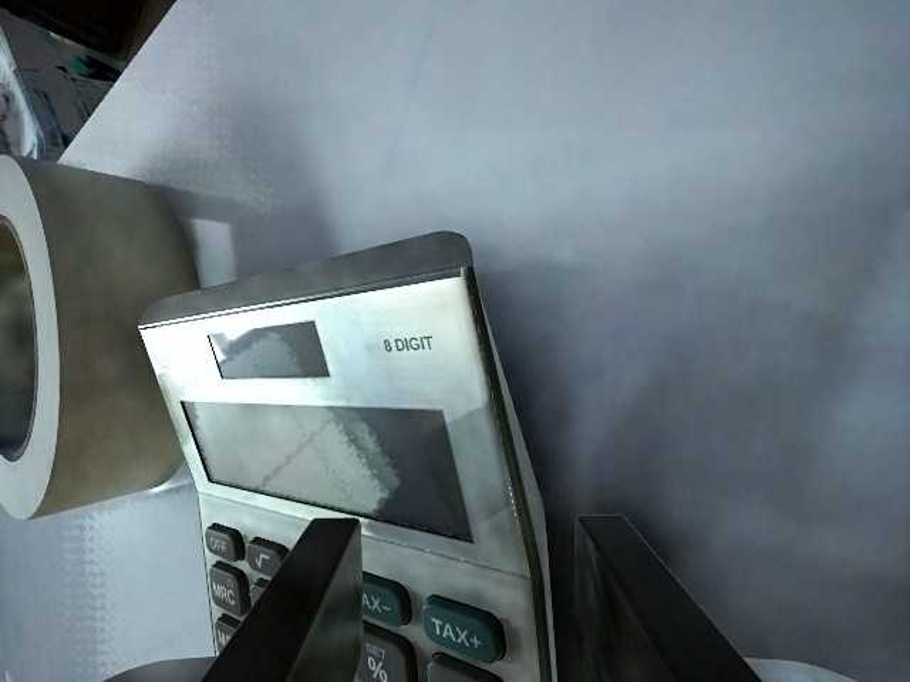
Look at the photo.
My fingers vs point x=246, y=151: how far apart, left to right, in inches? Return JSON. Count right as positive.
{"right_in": -2.4}
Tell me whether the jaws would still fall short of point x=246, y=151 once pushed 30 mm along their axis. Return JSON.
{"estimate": true}
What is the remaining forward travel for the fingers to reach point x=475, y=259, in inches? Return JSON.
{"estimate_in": 0.7}
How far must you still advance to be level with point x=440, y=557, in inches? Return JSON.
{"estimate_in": 0.2}
